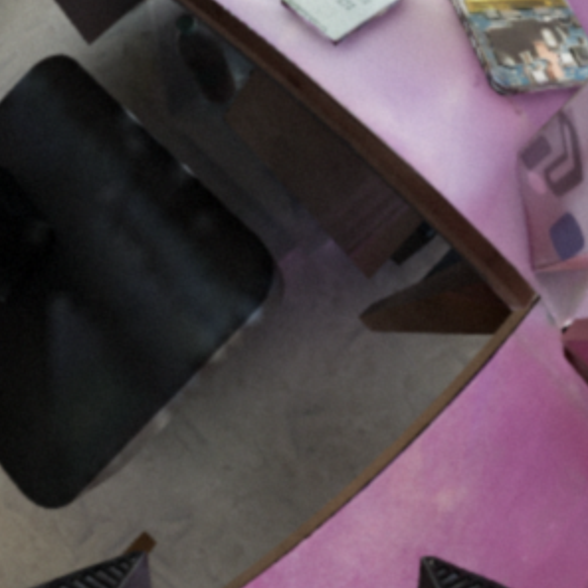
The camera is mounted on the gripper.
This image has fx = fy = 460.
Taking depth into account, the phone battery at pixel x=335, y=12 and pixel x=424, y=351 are 0.80 m apart.
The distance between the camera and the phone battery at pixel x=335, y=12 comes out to 0.20 m.
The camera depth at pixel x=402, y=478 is 0.18 m.
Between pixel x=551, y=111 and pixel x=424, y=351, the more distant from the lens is pixel x=424, y=351.
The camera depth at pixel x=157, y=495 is 0.92 m.
